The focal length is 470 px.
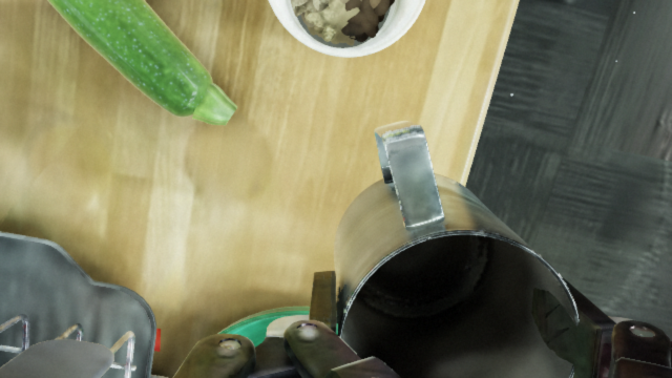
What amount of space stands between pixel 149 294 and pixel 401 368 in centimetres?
22.0

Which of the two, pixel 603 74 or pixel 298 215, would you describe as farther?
pixel 603 74

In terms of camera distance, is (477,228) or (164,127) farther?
(164,127)

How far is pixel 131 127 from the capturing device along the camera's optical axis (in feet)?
0.993

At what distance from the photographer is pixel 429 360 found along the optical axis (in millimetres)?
184

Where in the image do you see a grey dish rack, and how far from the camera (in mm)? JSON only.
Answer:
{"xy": [76, 361], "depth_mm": 231}

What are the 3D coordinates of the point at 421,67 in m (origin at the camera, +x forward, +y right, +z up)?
(0.297, 0.054, 0.076)

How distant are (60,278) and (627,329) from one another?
0.316m

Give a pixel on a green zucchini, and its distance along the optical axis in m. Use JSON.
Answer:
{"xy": [145, 58], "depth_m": 0.257}

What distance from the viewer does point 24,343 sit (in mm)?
280

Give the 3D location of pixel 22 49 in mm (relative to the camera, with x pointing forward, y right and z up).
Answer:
(290, -192, 85)

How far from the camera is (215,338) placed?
11.3 centimetres

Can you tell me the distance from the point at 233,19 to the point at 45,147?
0.147m

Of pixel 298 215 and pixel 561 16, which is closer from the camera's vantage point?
pixel 298 215

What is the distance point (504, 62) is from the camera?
3.388ft

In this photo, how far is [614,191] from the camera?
1.111m

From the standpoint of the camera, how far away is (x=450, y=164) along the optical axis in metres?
0.313

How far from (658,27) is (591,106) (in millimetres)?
208

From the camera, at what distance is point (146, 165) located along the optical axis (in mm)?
309
